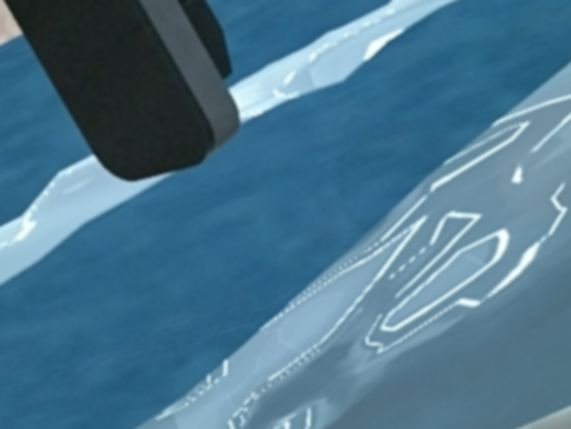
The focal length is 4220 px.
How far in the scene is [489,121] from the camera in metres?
0.911

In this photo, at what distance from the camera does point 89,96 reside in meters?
0.524

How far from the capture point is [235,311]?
34.40 inches

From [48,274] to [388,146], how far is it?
0.269 feet

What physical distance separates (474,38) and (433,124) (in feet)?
0.147

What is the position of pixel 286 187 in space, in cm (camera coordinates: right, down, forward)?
(0.0, -0.6, 92.6)

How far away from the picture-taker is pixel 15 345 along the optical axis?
0.908 m

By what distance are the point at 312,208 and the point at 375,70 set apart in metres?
0.072

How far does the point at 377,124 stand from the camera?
93.8cm

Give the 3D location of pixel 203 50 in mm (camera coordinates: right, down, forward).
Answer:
(-10, -20, 515)

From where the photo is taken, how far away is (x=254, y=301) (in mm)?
874

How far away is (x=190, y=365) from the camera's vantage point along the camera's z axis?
0.857m

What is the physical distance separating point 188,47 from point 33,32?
22 millimetres

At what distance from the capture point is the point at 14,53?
3.602 feet

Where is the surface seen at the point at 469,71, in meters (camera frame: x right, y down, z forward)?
(0.041, -0.032, 0.944)

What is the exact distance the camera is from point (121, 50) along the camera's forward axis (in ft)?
1.688
